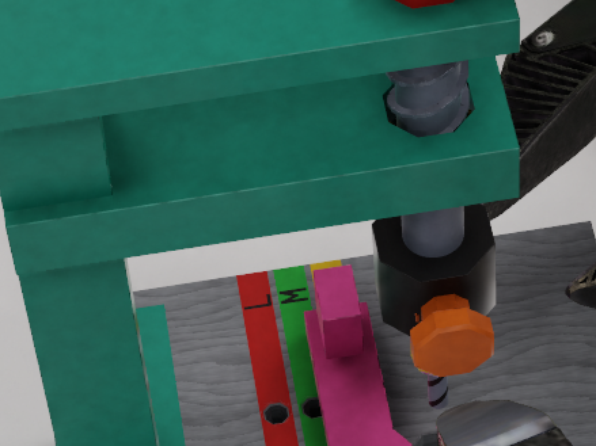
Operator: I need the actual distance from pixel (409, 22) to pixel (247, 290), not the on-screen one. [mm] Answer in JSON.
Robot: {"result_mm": 234}
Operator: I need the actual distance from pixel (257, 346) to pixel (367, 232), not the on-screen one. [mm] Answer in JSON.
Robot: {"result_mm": 116}
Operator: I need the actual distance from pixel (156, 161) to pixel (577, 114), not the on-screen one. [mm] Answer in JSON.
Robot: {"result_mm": 163}
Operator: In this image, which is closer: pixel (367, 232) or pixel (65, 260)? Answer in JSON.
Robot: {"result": "pixel (65, 260)"}
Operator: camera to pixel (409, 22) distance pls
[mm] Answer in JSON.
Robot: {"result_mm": 673}
